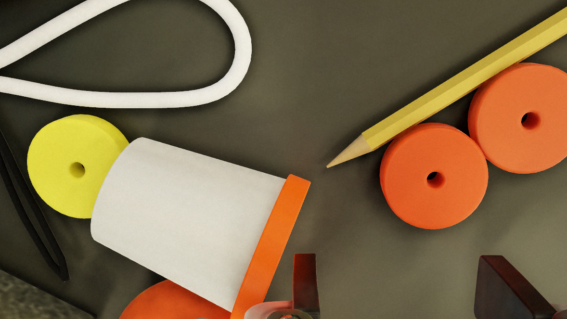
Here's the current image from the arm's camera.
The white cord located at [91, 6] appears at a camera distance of 6.6 inches.
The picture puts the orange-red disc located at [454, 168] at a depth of 6.7 inches.
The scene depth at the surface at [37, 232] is 7.7 inches.
